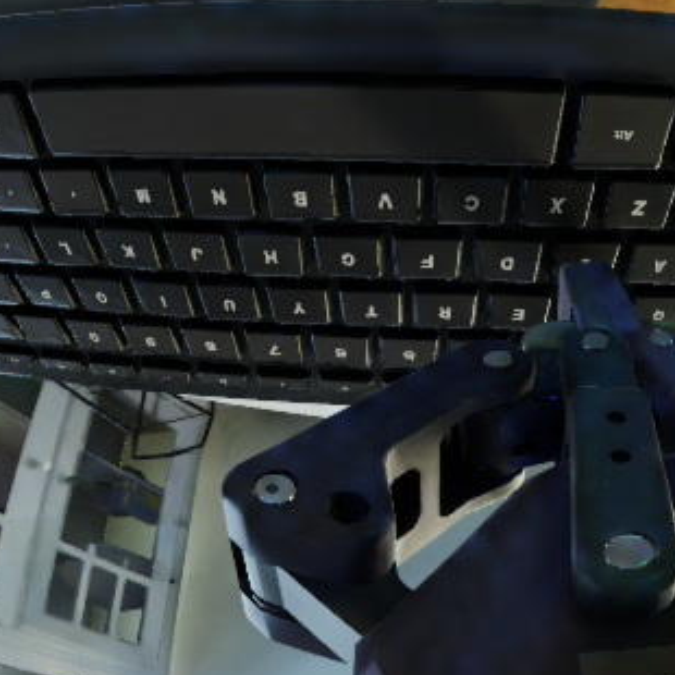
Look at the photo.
| greater camera distance (point (105, 212), point (46, 286)) | Point (46, 286). |
| greater camera distance (point (604, 580), point (131, 96)) | Point (131, 96). |
| greater camera distance (point (364, 499), point (46, 127)) | Point (46, 127). |
| depth at point (623, 140) | 14 cm. |
| Euclidean distance point (46, 127) to point (604, 580) | 14 cm. |
